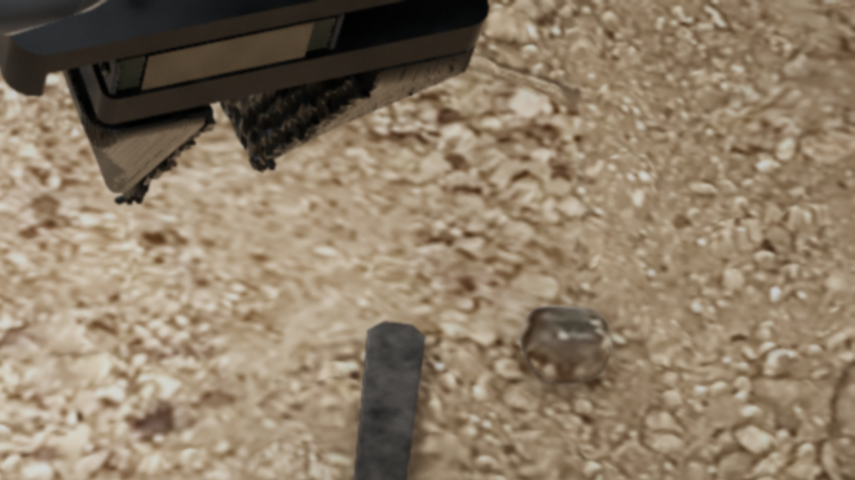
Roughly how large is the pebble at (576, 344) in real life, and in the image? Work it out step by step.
Physical size ≈ 1.8 cm
Endpoints: (521, 344), (610, 344)
Apparent size = 610 - 521 = 89 px
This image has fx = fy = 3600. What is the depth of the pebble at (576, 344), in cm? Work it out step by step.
Depth = focal length × physical size / apparent size = 3600 × 1.8 / 89 = 72.8 cm
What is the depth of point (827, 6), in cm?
82.2
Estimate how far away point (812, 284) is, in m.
0.76
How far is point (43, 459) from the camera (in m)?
0.71
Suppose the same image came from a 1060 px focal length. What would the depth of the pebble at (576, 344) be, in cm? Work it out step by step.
Depth = focal length × physical size / apparent size = 1060 × 1.8 / 89 = 21.4 cm
